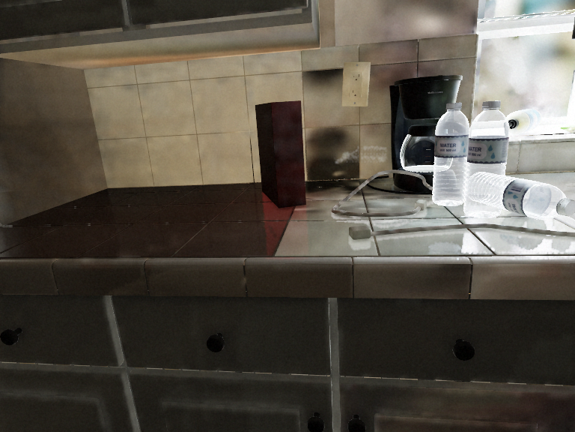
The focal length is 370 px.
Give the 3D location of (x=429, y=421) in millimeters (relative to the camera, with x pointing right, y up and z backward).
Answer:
(221, -318, -568)

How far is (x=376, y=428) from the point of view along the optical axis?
23.04 inches

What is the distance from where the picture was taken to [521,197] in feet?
2.039

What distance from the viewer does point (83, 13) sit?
0.706 m

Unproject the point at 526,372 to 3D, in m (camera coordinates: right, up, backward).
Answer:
(0.345, -0.225, -0.527)

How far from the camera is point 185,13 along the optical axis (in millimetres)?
681

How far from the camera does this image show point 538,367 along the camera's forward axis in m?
0.522

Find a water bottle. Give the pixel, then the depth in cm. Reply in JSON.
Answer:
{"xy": [479, 188], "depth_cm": 63.3}

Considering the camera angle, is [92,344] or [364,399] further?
[92,344]

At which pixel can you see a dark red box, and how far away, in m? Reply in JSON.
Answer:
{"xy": [271, 116], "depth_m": 0.750}

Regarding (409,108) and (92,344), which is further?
(409,108)

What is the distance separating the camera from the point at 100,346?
0.618 meters

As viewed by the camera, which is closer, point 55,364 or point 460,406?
point 460,406

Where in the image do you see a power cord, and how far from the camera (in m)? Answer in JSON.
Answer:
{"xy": [363, 234], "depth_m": 0.580}

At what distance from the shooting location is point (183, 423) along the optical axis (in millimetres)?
637

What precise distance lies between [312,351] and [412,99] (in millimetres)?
602

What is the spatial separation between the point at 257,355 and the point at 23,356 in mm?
427

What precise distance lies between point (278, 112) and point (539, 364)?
2.000 feet

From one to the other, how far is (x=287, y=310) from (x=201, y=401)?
0.239 meters

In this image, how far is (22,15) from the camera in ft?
2.371
